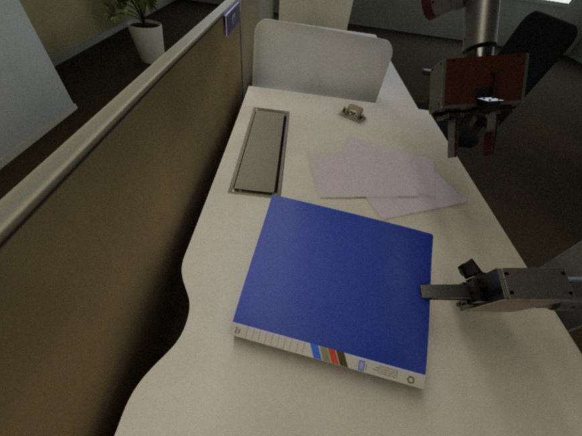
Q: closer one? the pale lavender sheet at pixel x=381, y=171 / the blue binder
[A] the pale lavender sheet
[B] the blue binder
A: [B] the blue binder
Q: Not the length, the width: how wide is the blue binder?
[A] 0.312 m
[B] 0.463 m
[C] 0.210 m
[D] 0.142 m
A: [A] 0.312 m
